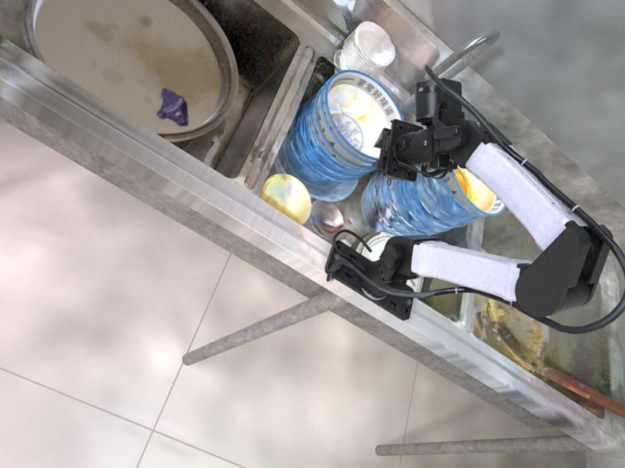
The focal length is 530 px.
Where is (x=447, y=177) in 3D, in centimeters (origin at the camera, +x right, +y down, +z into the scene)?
(27.5, -11.5, 107.0)

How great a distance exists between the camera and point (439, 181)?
108.2 cm

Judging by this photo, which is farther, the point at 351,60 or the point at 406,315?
the point at 351,60

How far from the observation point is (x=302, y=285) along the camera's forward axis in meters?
1.123

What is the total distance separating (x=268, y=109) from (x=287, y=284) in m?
0.369

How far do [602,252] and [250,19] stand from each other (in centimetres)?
82.6

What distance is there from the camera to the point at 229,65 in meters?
1.100

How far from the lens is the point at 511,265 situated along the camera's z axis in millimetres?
718

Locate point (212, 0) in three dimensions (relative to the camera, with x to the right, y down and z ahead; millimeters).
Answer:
(-207, -487, 1113)

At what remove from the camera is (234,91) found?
1080mm

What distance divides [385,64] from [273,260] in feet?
1.552

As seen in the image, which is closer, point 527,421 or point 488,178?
point 488,178

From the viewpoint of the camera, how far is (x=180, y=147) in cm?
110.3

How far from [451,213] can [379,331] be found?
0.312 m

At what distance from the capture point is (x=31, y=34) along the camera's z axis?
0.881 m

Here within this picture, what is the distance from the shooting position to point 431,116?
826mm

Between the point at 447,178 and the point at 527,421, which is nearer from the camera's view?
the point at 447,178
